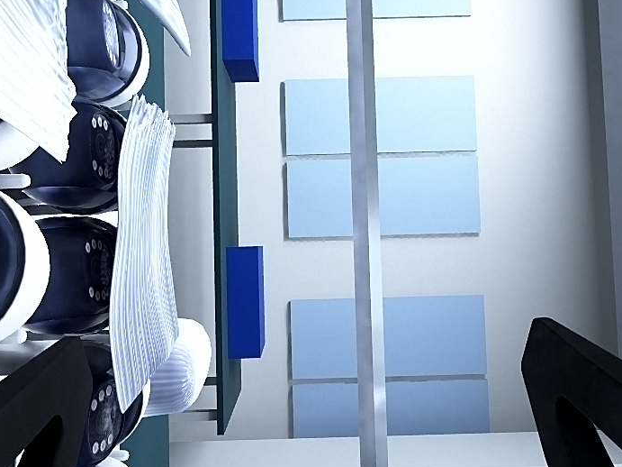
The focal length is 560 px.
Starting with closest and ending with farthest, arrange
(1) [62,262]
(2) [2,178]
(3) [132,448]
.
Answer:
(2) [2,178], (1) [62,262], (3) [132,448]

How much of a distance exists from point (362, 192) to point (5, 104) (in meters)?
0.404

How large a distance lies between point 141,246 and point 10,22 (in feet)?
0.857

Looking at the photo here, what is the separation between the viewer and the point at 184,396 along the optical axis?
71.2 centimetres

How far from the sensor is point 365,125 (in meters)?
0.579

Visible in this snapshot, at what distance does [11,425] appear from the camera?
0.084 m

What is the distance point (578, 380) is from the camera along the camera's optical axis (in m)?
0.093

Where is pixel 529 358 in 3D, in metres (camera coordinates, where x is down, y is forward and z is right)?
(0.025, 0.112, 0.043)

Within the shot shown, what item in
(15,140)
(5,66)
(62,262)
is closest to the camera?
(5,66)

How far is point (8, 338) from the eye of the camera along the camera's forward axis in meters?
0.397

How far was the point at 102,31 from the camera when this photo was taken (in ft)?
1.631

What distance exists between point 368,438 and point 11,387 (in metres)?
0.592

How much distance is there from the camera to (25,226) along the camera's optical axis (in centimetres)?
34.9

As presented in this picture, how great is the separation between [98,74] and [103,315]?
0.738 feet

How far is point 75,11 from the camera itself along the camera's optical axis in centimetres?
48.4

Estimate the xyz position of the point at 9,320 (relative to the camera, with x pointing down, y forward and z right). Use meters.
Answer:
(0.053, 0.342, -0.186)

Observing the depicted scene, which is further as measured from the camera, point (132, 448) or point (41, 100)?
point (132, 448)

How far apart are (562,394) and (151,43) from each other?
145.7 cm

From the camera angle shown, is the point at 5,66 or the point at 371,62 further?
the point at 371,62

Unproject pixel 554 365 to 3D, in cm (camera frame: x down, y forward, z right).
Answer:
(2.4, 10.1, 4.3)

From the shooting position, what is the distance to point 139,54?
22.71 inches

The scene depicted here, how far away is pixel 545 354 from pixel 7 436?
0.301 feet

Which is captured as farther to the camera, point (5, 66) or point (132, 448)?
point (132, 448)
